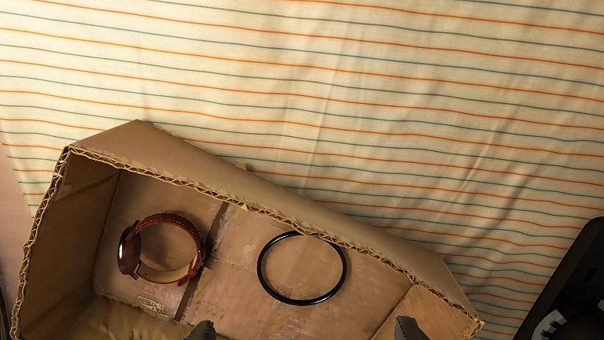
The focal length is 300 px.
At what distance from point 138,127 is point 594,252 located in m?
0.33

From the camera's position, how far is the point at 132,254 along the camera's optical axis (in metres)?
0.21

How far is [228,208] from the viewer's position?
220 millimetres

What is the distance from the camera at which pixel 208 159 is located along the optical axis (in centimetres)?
19.3

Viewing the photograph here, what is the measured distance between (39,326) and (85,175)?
11.4 cm

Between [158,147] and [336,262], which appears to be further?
[336,262]

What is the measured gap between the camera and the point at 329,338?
0.868 ft

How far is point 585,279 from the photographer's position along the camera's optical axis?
0.767 feet

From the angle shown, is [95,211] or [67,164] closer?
[67,164]

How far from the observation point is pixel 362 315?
25.5 centimetres

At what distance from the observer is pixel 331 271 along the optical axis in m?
0.24

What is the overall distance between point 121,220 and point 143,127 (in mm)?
80

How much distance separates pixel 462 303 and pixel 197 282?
192 millimetres

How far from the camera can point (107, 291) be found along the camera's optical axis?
0.816 ft

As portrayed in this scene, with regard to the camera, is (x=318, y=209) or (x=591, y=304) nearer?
(x=318, y=209)

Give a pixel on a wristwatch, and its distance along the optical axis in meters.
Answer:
[133,241], 0.208 meters

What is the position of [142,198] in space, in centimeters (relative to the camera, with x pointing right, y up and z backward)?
(-11.4, -2.1, -21.8)

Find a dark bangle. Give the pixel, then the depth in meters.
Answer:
[295, 234], 0.221 meters

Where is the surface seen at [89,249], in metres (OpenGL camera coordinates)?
(-0.154, -0.058, -0.220)
